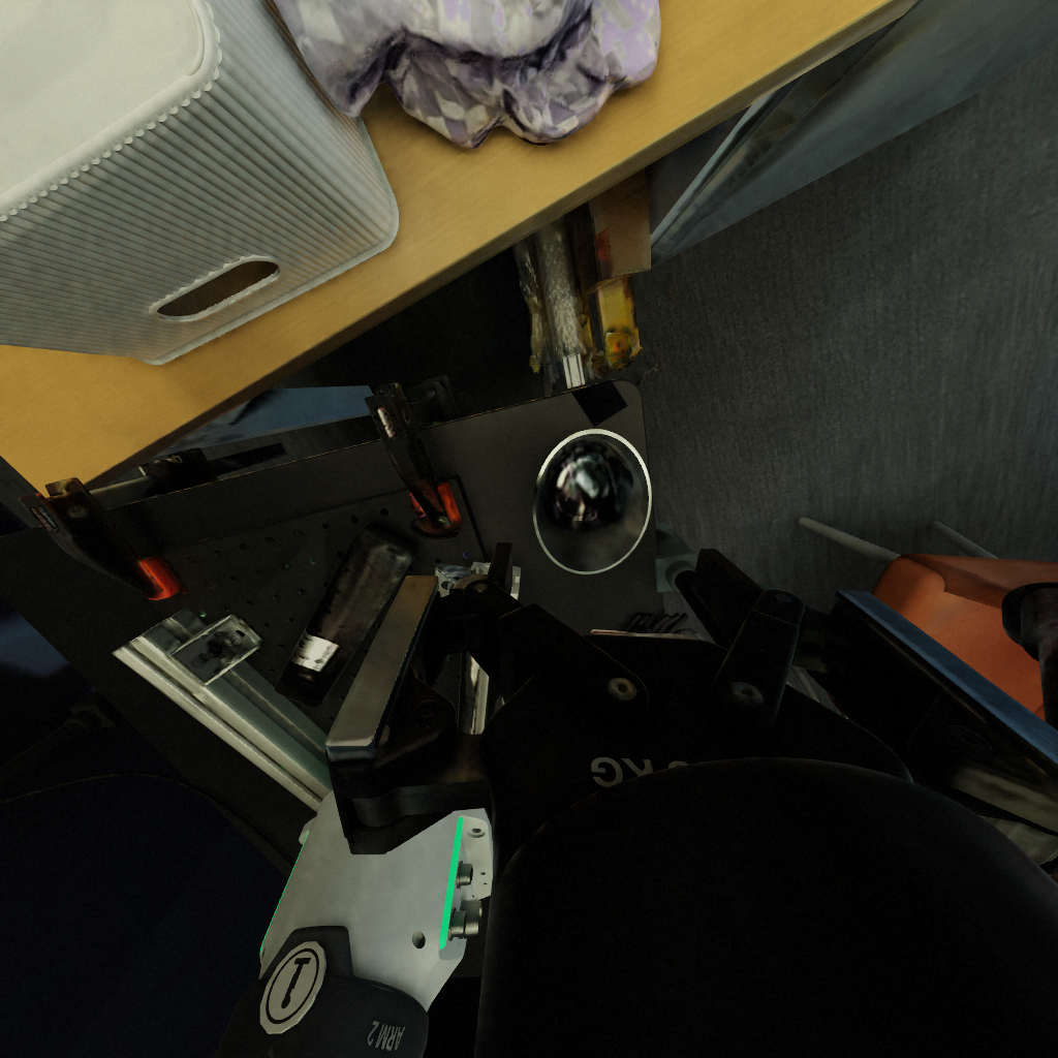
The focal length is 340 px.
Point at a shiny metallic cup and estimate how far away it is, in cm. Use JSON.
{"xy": [588, 499], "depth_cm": 26.5}
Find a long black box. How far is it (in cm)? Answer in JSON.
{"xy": [306, 677], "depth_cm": 29.6}
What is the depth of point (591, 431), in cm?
18.8
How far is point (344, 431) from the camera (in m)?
1.069
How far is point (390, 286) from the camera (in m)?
0.296
